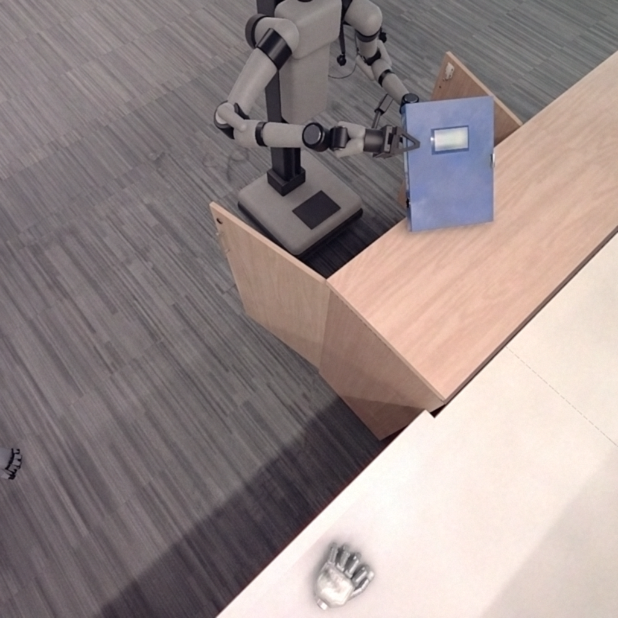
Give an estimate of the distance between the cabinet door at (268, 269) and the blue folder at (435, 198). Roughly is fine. ~2 feet
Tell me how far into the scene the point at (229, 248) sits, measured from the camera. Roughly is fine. ~4 feet
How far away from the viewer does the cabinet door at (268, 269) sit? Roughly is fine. ~4 feet
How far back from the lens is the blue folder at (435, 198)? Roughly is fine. ~3 feet
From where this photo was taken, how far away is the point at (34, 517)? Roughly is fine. ~5 feet
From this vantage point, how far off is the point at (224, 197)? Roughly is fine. ~7 feet
